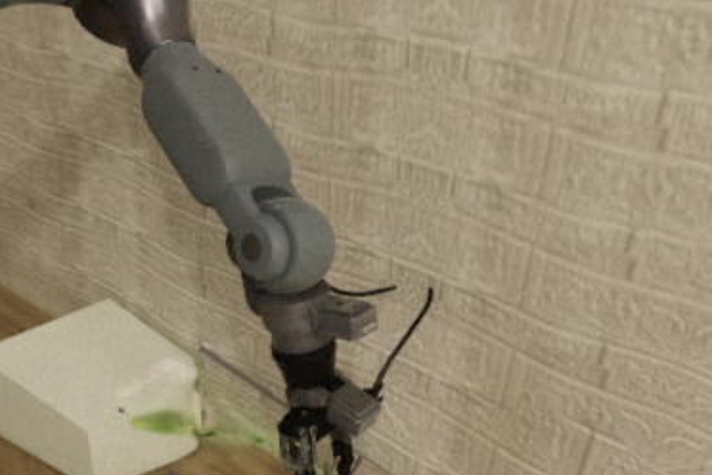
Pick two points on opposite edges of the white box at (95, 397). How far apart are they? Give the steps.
Real size ≈ 31.5 cm
Edges: (2, 435), (193, 359)
Apparent size = √((193 - 2)² + (435 - 359)²) = 206 px
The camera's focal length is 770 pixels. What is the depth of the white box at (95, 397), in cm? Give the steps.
Depth = focal length · real size / apparent size = 770 · 31.5 / 206 = 117.7 cm
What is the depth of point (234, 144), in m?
0.753
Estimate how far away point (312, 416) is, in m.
0.824
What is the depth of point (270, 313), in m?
0.768
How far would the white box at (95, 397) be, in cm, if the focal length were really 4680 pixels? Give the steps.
Depth = focal length · real size / apparent size = 4680 · 31.5 / 206 = 715.6 cm
